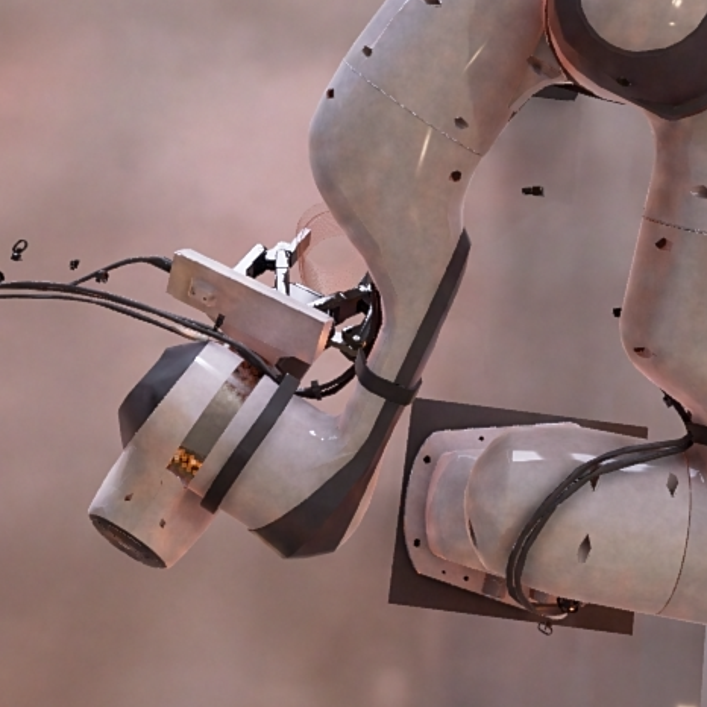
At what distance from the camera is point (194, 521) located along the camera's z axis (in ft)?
2.442

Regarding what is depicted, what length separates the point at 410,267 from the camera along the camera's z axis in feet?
2.071

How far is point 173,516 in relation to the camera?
72.4cm

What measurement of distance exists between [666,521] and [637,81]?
259mm

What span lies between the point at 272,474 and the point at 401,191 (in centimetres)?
20.6

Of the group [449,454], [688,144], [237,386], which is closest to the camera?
[688,144]

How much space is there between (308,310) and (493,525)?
9.35 inches

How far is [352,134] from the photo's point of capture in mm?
604

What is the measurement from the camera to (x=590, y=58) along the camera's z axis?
0.525 m

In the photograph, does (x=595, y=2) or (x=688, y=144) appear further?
(x=688, y=144)

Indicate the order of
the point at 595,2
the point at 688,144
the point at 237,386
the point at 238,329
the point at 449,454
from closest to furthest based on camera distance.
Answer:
1. the point at 595,2
2. the point at 688,144
3. the point at 237,386
4. the point at 238,329
5. the point at 449,454

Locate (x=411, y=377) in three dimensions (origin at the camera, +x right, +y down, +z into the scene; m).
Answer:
(0.038, 0.015, 0.659)

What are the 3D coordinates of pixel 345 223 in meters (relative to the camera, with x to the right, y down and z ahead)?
(-0.005, -0.082, 0.634)

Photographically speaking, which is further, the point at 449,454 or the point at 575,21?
the point at 449,454

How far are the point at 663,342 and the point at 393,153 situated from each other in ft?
0.638

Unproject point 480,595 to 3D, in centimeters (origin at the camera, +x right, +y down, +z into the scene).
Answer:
(12.2, 23.2, 97.7)

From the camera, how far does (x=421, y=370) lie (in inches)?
26.35

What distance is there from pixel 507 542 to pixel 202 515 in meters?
0.243

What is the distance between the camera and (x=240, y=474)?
67.4 centimetres

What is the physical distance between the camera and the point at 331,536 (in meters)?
0.684

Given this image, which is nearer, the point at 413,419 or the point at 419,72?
the point at 419,72

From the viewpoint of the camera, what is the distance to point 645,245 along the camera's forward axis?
0.605 metres

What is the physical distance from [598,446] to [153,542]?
0.315 m
